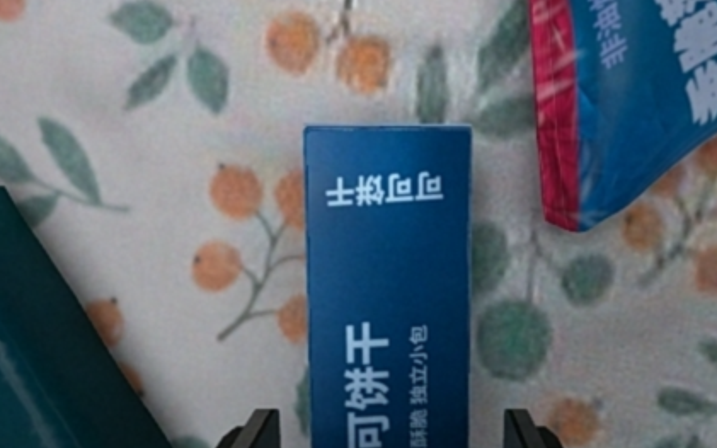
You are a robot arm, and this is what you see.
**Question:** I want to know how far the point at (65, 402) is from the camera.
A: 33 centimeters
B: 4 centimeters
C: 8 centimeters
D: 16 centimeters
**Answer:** D

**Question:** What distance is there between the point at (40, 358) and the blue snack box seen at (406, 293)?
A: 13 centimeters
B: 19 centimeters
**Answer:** A

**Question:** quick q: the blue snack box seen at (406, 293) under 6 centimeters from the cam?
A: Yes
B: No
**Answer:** B

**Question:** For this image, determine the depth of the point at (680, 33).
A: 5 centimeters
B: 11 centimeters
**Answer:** B

